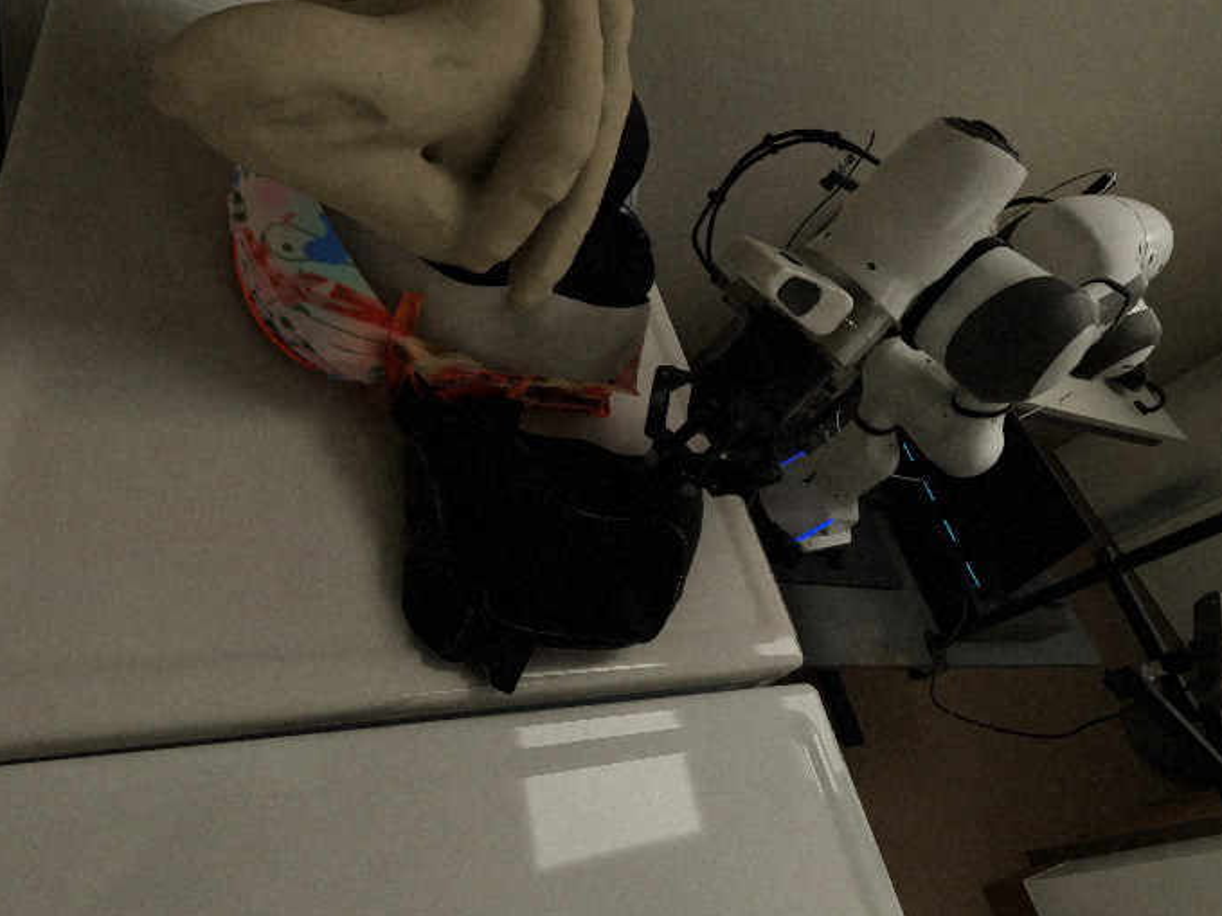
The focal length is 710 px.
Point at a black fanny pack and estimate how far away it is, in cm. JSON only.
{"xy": [531, 569], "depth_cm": 46.3}
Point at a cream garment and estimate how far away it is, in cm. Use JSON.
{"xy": [440, 4], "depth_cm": 38.4}
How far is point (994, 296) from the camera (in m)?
0.51
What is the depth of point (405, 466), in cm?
54.7
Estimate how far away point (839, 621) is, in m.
1.32
